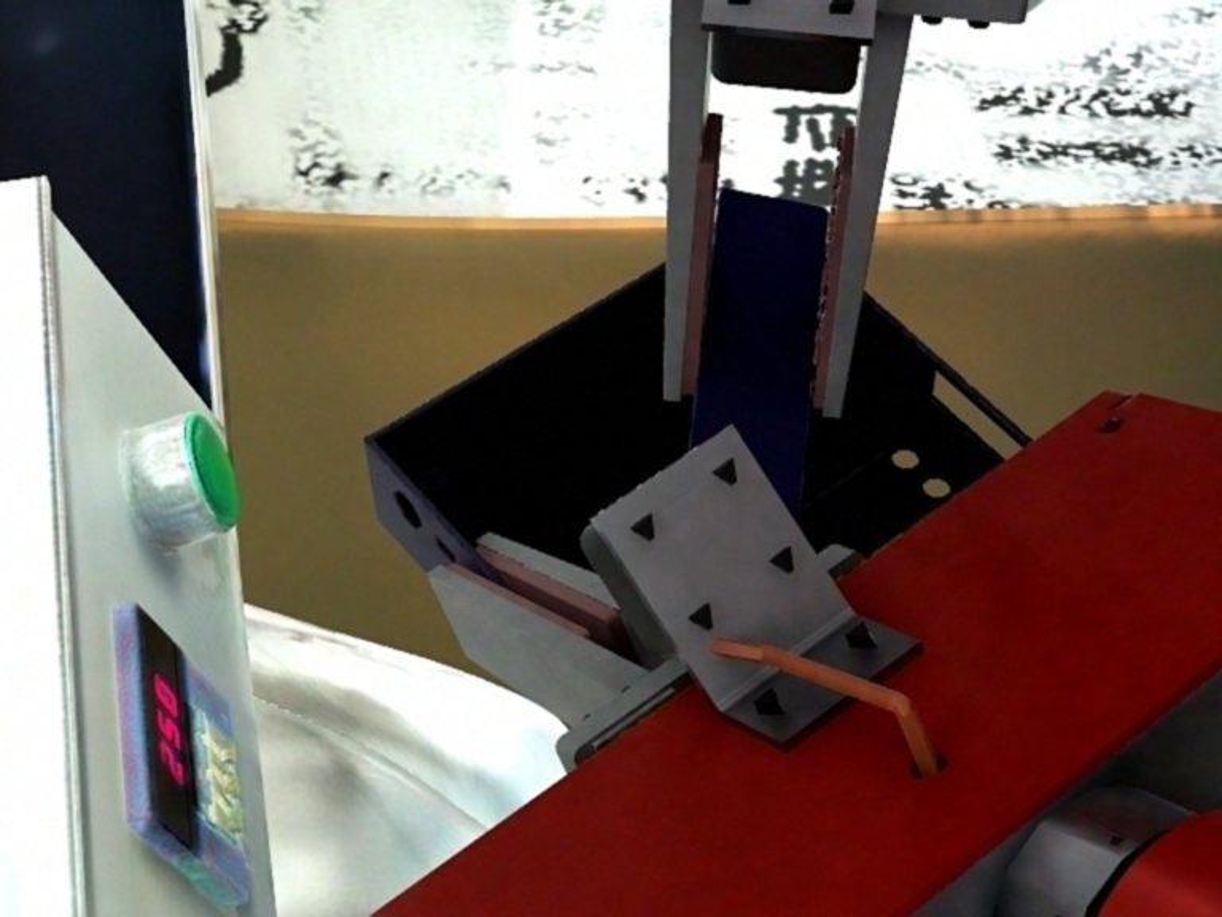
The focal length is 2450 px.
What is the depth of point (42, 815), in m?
0.451
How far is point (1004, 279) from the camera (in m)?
0.839
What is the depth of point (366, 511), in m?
0.944
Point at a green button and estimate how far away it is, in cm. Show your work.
Pixel: (214, 464)
Endpoints: (193, 412), (231, 528)
Apparent size = √((231 − 193)² + (528 − 412)²) = 122 px
Real size ≈ 2.7 cm
Distance from the camera = focal length × real size ÷ apparent size = 2450 × 2.7 ÷ 122 = 54.2 cm
